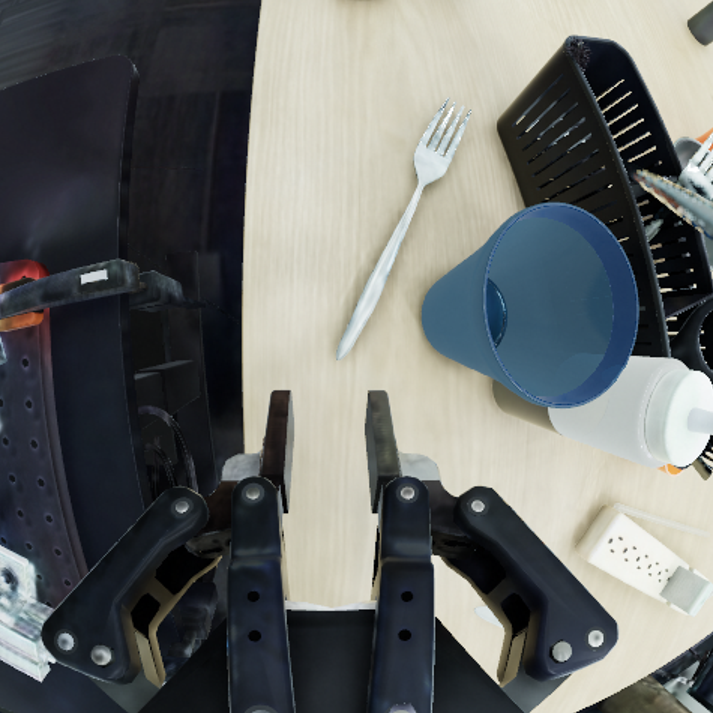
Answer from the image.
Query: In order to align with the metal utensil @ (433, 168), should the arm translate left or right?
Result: The answer is right.
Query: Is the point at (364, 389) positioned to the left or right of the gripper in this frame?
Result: Right, that's it.
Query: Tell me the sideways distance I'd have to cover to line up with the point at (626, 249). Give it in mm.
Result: Looks like 162mm right.
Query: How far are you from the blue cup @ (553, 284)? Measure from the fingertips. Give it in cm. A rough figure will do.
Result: My estimate: 15cm.
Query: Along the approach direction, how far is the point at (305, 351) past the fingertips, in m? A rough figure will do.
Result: 0.10m more.
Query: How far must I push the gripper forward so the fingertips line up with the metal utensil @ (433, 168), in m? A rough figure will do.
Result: Approximately 0.18m.
